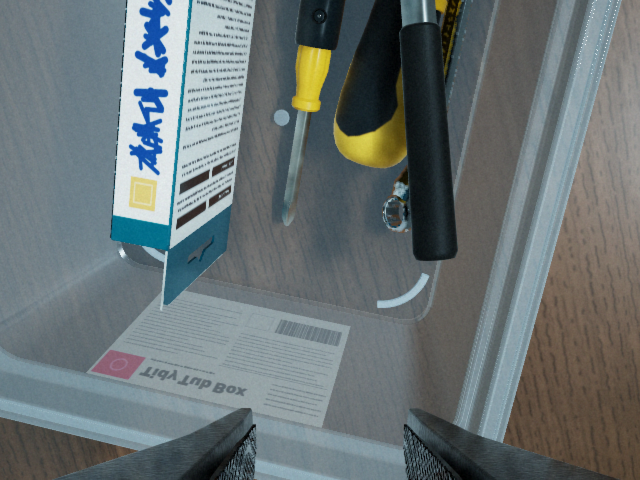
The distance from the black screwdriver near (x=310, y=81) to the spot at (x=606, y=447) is eight inches.
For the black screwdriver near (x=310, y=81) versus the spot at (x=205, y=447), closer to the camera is the spot at (x=205, y=447).
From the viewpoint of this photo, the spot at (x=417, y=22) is nine inches away.
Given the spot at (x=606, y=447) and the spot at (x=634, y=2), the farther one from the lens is the spot at (x=606, y=447).
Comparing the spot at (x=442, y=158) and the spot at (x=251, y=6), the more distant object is the spot at (x=251, y=6).
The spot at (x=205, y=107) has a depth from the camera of nine inches.
